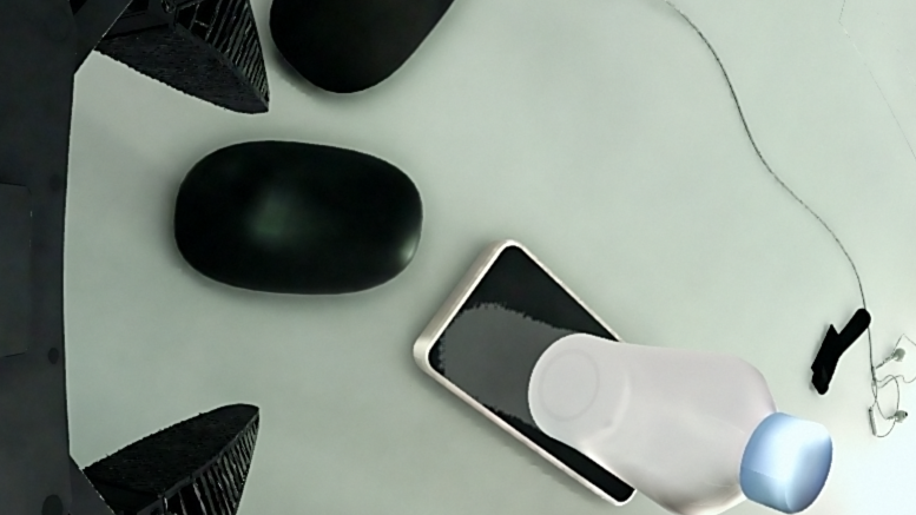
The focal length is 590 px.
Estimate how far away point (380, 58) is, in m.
0.240
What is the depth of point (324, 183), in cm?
22.0
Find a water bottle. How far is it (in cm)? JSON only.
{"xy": [654, 431], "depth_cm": 19.3}
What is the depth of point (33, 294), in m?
0.062
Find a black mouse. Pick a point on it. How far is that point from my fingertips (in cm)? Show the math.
Where the fingertips would meet: pixel (272, 259), depth ≈ 19.6 cm
Black mouse: pixel (255, 225), depth ≈ 21.2 cm
Ahead = object depth - fingertip depth = 21.2 - 19.6 = 1.6 cm
Right of the fingertips ≈ -1.3 cm
Down from the fingertips ≈ -1.4 cm
Straight-line distance = √(ahead² + right² + down²) = √(1.6² + (-1.3)² + (-1.4)²) = 2.5 cm
